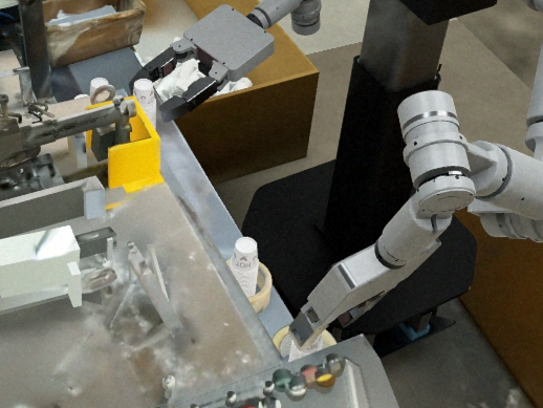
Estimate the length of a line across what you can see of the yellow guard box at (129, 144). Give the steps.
Physical size ≈ 7.7 cm
Endpoints: (112, 146), (160, 141)
Size in the image = √((160 − 112)² + (146 − 141)²) = 48 px
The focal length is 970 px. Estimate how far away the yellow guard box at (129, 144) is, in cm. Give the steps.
Depth = focal length × physical size / size in the image = 970 × 7.7 / 48 = 155.6 cm
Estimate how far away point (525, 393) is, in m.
2.41
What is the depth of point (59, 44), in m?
2.06
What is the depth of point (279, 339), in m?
1.55
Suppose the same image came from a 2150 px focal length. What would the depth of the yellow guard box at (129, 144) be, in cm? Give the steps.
Depth = focal length × physical size / size in the image = 2150 × 7.7 / 48 = 344.9 cm
